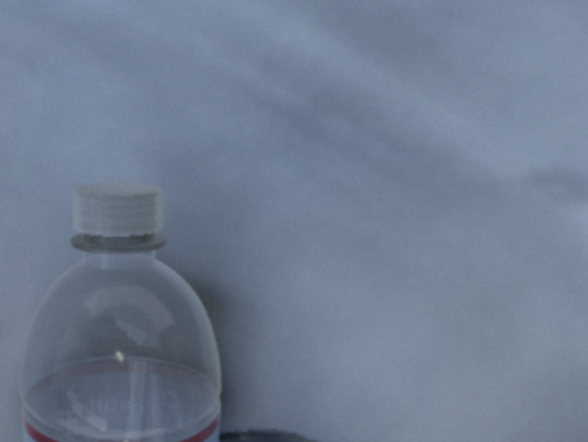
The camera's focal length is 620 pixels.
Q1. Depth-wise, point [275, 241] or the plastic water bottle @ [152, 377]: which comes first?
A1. Looks like the plastic water bottle @ [152, 377].

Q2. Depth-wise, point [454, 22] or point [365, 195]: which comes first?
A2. Looks like point [454, 22].

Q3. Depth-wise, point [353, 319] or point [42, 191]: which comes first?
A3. Looks like point [42, 191].

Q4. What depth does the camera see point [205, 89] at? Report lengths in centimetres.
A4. 21.0 centimeters or so.

